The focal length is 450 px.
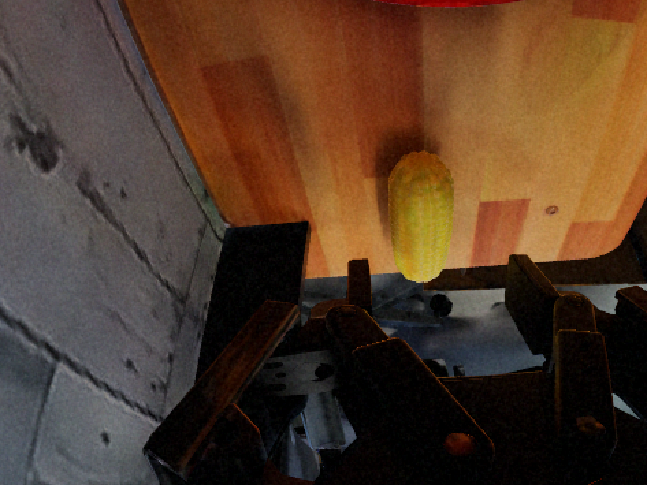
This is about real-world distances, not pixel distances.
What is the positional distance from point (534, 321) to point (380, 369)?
0.231 ft

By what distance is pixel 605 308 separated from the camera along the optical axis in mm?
1521

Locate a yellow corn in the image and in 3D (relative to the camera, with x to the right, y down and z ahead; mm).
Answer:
(413, 190), at (38, -22, 187)

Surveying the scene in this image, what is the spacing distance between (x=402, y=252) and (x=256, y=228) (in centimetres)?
8.4

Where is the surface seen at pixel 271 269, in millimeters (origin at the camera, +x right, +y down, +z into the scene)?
(-27, 14, 233)

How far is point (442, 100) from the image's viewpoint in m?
0.181

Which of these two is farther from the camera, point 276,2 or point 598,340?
point 276,2

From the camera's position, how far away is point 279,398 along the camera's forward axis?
120 millimetres

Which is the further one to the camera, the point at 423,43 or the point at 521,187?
the point at 521,187

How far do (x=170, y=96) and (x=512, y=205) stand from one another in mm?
182

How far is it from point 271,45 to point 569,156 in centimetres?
15.0

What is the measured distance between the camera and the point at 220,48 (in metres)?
0.165

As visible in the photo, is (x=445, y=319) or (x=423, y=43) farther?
(x=445, y=319)

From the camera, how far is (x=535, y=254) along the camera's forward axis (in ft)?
0.873

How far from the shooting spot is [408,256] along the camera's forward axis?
22.3 centimetres

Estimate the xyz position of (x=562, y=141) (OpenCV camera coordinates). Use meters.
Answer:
(0.114, -0.050, 0.191)

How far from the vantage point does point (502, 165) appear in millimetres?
208

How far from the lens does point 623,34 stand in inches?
5.57
